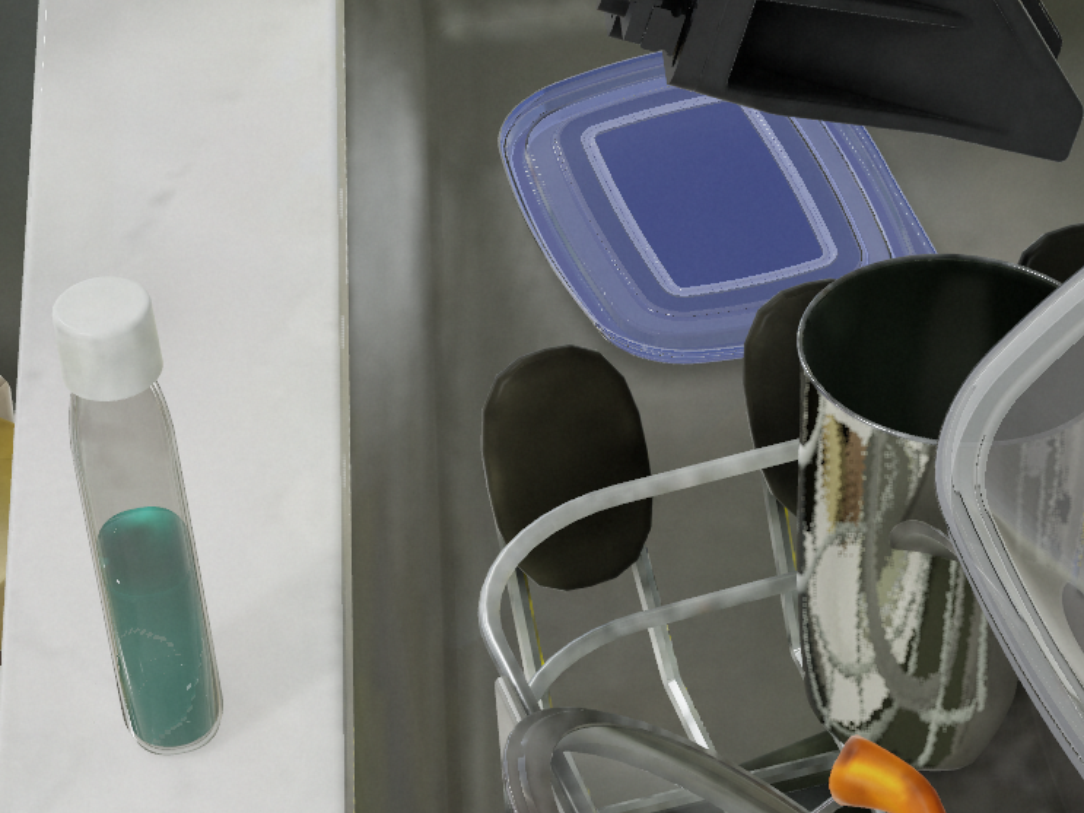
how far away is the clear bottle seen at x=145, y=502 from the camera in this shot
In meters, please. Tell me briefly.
1.42m from the camera.
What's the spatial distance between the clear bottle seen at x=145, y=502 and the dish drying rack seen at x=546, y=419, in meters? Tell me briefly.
It's about 0.12m.
